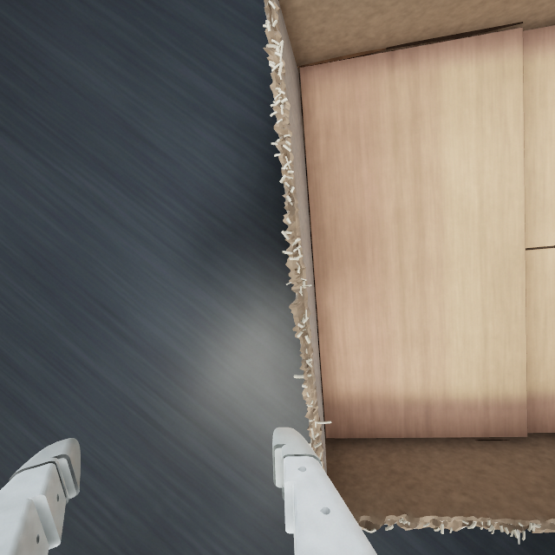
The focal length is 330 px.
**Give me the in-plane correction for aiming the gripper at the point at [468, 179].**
right by 8.8 centimetres, then up by 6.2 centimetres

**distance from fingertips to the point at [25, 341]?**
14.8 centimetres

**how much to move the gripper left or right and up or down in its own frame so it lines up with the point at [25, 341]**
left by 11.8 centimetres, then down by 1.9 centimetres

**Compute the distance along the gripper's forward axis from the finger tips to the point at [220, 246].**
8.1 centimetres

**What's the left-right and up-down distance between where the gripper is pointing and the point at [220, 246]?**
left by 1.2 centimetres, then up by 3.2 centimetres

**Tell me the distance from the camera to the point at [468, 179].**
12.7 centimetres

